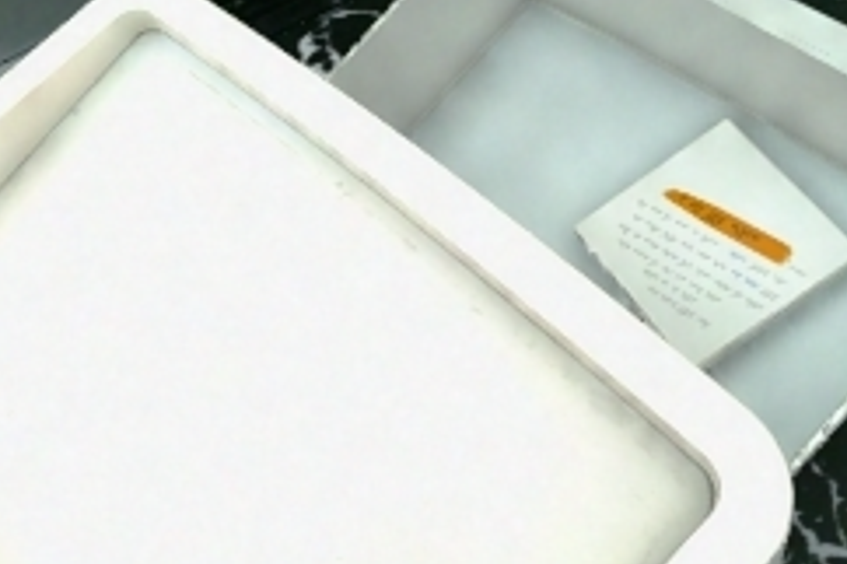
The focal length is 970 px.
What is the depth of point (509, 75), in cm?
46.3
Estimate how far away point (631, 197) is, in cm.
40.4
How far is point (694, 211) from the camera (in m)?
0.392
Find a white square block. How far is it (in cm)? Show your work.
Pixel: (764, 253)
Opposite edges: (633, 304), (797, 187)
Span in pixels = √((797 − 633)² + (304 − 187)²) = 201 px
True span ≈ 7.8 cm
Depth = focal length × true span / span in pixels = 970 × 7.8 / 201 = 37.6 cm
